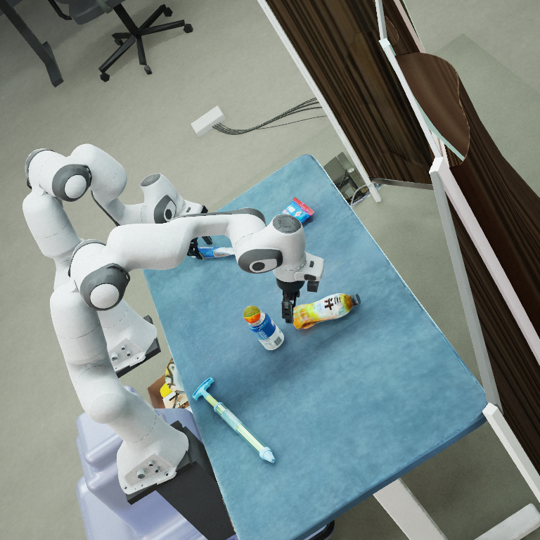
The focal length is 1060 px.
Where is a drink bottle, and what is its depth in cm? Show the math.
Position in the image: (315, 311)
Endpoints: (319, 300), (325, 320)
Size in the image = √((325 - 319)² + (320 - 300)²) = 21 px
True size ≈ 5.9 cm
Distance from the camera = focal length × true size / size in the image = 1060 × 5.9 / 21 = 297.8 cm
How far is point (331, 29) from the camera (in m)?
3.605
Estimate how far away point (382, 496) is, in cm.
279.2
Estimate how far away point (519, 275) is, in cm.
223.4
